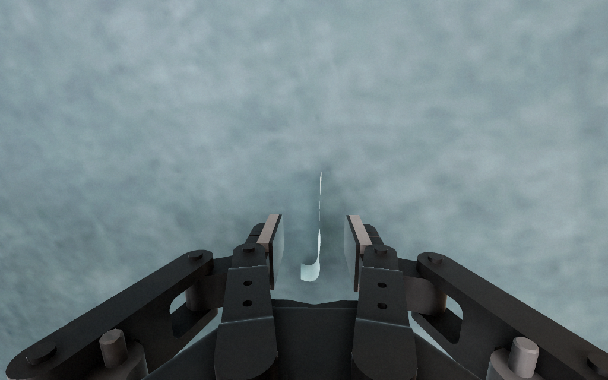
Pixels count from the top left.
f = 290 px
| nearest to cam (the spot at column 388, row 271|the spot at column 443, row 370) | The spot at column 443, row 370. |
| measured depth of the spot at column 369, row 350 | 2.2 inches. |
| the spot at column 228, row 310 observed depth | 2.8 inches. |
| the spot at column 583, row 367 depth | 2.4 inches. |
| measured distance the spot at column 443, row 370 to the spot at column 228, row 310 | 2.0 inches. |
